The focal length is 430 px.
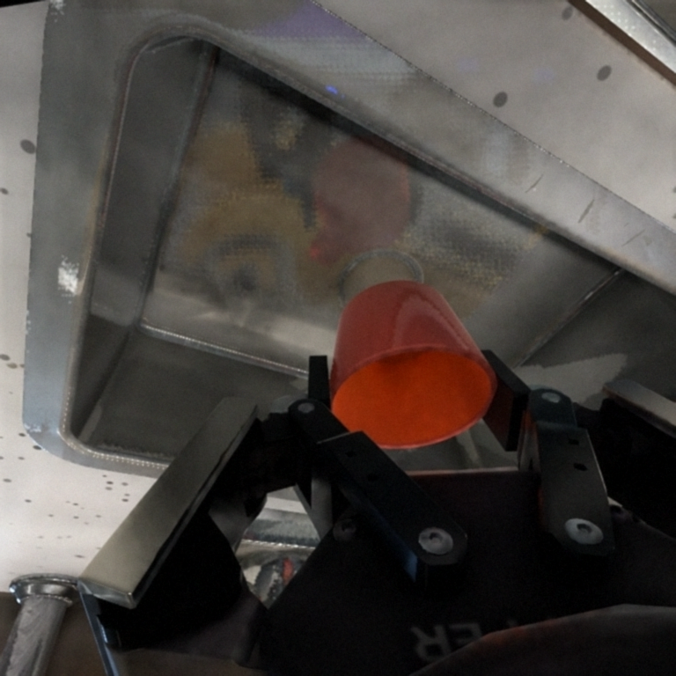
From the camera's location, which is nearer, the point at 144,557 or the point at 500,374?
the point at 144,557

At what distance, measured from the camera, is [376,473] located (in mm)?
87

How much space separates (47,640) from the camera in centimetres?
25.0

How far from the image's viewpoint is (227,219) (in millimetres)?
185

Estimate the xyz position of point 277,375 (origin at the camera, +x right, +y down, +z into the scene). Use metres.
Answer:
(-0.034, 0.021, 0.245)

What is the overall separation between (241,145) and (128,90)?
79mm

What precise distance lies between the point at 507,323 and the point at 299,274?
0.392 ft

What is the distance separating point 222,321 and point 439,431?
12.3 centimetres

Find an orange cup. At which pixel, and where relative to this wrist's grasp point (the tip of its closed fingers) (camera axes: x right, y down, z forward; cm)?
(407, 364), offset (0.7, 0.0, 1.4)

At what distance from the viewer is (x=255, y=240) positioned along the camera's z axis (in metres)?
0.193

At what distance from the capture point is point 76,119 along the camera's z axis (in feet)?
0.302

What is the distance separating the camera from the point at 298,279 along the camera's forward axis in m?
0.210

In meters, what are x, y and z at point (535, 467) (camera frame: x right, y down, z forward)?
(0.043, 0.028, 0.095)

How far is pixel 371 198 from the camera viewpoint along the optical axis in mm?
184

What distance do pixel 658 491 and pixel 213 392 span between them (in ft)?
0.597

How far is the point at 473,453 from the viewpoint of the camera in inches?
10.79

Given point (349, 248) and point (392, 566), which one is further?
point (349, 248)

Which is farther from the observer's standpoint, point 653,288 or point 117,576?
point 653,288
